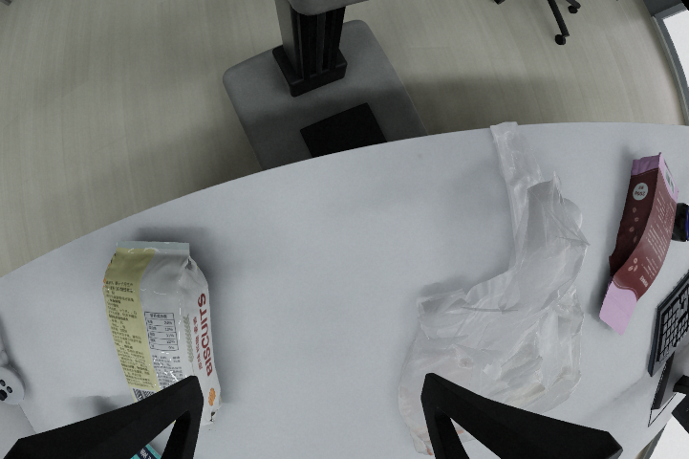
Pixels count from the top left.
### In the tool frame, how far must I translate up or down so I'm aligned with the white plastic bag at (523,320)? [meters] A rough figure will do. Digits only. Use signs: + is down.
0.02

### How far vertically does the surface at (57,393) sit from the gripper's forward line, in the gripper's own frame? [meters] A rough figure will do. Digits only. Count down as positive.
0.15

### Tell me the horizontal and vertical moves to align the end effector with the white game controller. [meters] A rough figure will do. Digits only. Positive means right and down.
(-0.40, 0.14)

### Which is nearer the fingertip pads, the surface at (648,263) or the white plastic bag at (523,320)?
white plastic bag

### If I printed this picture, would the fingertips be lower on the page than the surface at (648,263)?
yes

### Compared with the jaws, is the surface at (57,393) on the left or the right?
left

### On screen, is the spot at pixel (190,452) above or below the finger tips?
below

